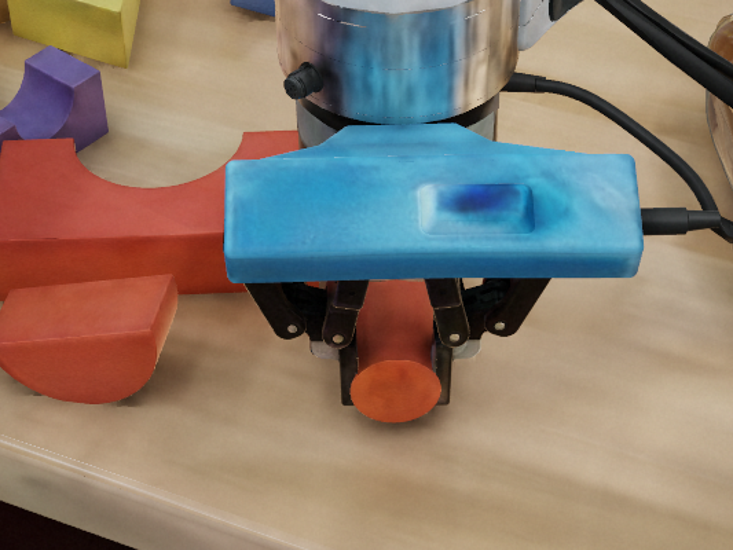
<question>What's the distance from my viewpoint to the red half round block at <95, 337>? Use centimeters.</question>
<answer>79.7 centimeters</answer>
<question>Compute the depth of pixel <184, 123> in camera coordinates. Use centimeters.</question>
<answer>97.5 centimeters</answer>
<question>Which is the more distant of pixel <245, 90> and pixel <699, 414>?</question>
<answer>Pixel <245, 90></answer>
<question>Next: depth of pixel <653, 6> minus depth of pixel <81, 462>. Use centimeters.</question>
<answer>24.4 centimeters</answer>
